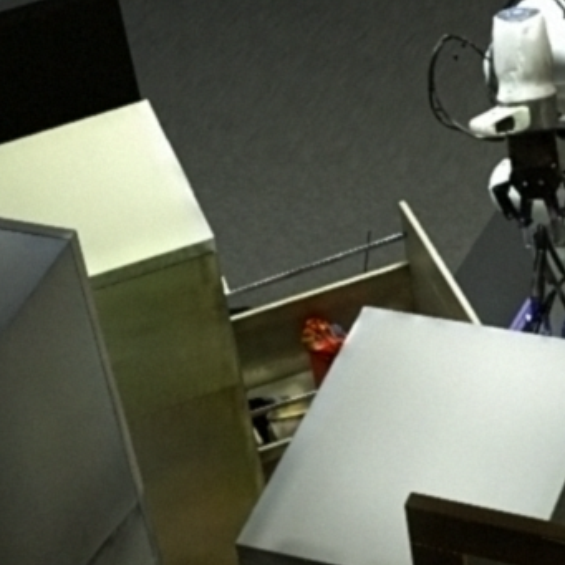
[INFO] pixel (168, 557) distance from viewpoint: 3.43 metres
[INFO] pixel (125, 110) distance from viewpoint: 3.34 metres
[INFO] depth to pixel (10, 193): 3.22 metres
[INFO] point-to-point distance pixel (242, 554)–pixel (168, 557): 0.72 metres
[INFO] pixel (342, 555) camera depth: 2.69 metres
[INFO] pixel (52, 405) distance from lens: 2.41 metres
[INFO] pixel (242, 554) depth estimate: 2.74 metres
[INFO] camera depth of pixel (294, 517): 2.75 metres
